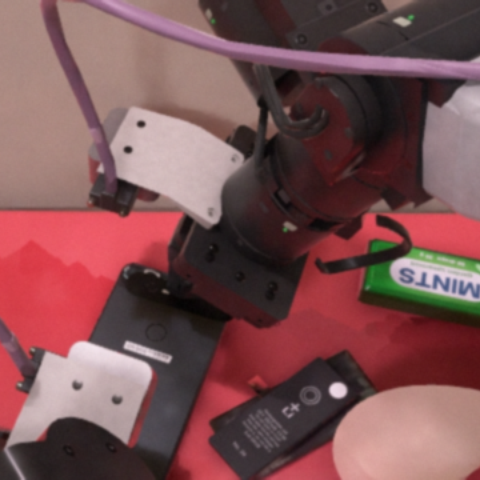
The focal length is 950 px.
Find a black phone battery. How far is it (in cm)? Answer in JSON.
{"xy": [240, 439], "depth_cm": 54.9}
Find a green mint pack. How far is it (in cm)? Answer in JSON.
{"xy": [399, 284], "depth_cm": 59.3}
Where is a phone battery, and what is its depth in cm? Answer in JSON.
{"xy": [363, 383], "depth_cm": 57.3}
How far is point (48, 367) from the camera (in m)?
0.447
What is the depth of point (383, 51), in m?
0.346
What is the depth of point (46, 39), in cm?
55.2
